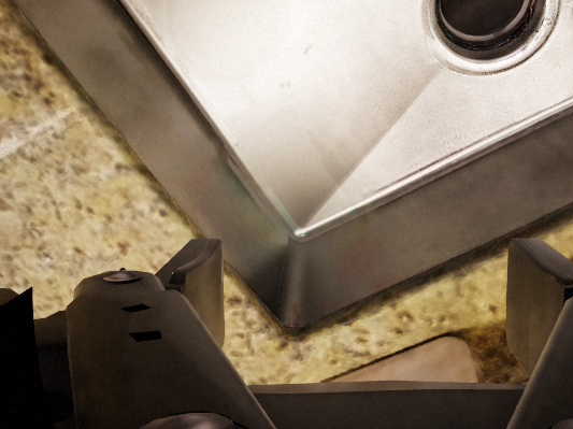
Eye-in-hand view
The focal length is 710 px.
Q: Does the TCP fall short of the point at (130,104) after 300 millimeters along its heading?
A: yes
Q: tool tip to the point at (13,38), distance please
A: Approximately 370 millimeters.
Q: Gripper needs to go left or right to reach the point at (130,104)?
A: Left, as far as I can tell.
